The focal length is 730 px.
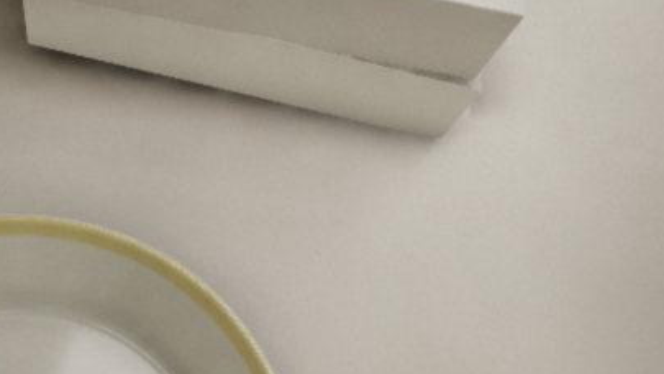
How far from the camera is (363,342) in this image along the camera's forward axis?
11.72 inches

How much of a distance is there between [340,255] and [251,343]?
7.7 cm

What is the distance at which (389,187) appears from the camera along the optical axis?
0.33 metres

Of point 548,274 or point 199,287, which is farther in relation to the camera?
point 548,274

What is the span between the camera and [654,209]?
370mm

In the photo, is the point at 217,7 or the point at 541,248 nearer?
the point at 217,7

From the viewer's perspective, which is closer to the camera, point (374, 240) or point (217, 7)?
point (217, 7)

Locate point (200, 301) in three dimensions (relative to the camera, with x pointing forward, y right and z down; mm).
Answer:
(251, -46, 40)

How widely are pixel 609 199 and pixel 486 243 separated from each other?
0.242 feet

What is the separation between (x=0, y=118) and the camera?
297mm

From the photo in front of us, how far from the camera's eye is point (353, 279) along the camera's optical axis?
30.9 centimetres

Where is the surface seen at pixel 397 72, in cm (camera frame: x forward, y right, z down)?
(31.1, 2.7, -4.8)

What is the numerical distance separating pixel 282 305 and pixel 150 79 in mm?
119

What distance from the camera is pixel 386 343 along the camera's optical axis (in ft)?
0.98

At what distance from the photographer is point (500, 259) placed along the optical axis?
0.33 metres

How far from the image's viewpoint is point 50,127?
11.87 inches

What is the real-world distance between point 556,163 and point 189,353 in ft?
0.68
